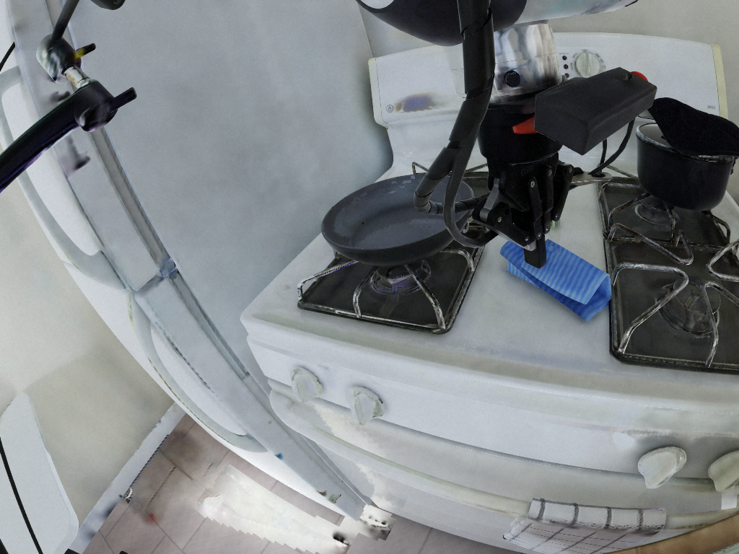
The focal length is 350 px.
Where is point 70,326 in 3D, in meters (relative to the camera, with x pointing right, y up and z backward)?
(-1.212, -0.200, -1.020)

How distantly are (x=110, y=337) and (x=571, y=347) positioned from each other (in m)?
1.60

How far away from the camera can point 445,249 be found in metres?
0.42

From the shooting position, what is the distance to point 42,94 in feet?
0.70

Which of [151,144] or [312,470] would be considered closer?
[151,144]

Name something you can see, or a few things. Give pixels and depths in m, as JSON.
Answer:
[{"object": "black saucepan", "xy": [698, 183], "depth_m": 0.301}, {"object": "burner grate", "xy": [429, 295], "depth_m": 0.360}, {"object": "black cloth mitt", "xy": [713, 138], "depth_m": 0.274}]

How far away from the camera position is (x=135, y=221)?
0.36 m

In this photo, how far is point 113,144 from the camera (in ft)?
1.02

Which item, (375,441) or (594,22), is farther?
(594,22)

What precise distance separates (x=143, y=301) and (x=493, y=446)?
450 mm

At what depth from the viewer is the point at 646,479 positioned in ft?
0.73

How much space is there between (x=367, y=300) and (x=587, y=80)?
0.37 metres

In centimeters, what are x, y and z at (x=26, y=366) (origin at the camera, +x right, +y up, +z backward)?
(-133.2, -34.6, -83.2)

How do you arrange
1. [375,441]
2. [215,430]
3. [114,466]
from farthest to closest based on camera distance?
[114,466] > [215,430] > [375,441]

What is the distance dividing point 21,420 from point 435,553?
4.545 ft

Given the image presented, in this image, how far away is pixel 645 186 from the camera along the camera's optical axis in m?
0.39

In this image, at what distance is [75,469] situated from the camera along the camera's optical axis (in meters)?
0.96

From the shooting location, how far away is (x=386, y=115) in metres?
0.71
